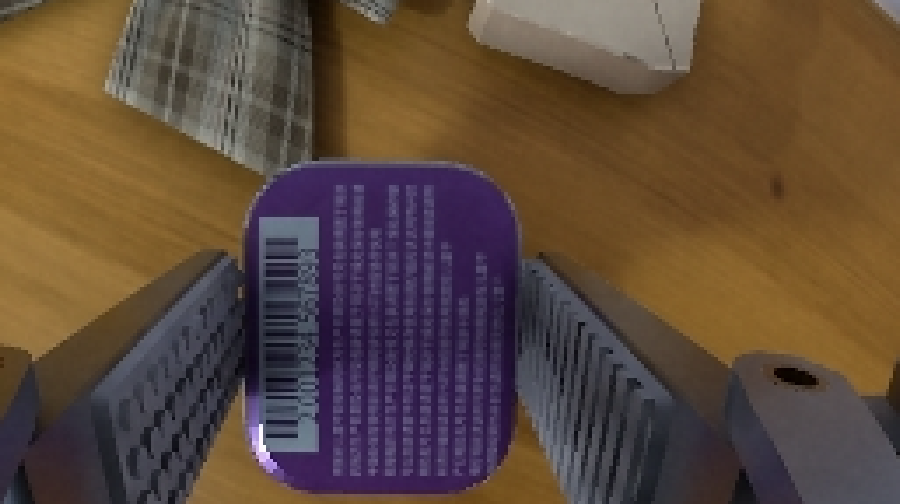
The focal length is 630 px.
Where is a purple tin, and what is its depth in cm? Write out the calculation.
Pixel: (334, 253)
Edges: (381, 161), (381, 492)
Size in pixels = 492 − 161 = 331 px
Physical size ≈ 5.4 cm
Distance from the camera = focal length × physical size ÷ size in pixels = 630 × 5.4 ÷ 331 = 10.3 cm
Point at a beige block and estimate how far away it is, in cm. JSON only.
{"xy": [572, 19], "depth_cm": 13.1}
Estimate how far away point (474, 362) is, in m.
0.100
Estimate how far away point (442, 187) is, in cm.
9.8
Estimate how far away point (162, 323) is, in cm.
6.9
